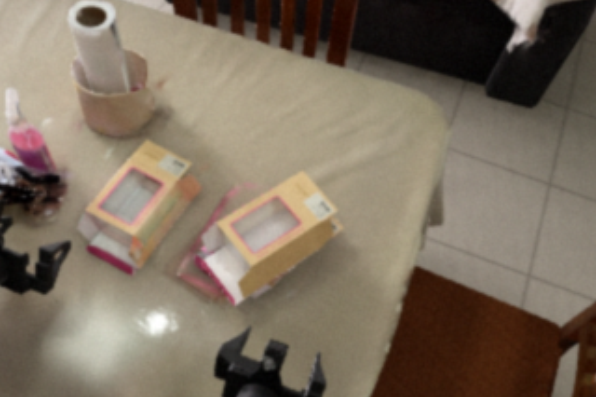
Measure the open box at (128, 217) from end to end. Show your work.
Real span ≈ 21.3 cm
Edges: (98, 257), (176, 156)
Span in pixels = √((176 − 98)² + (257 − 156)²) = 128 px
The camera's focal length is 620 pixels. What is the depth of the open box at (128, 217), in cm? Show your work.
Distance from the camera = focal length × real span / span in pixels = 620 × 21.3 / 128 = 103.2 cm
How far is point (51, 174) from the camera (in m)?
1.009
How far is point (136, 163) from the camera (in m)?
1.043
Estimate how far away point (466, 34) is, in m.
2.067
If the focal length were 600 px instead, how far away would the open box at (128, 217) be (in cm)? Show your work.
Distance from the camera = focal length × real span / span in pixels = 600 × 21.3 / 128 = 99.8 cm
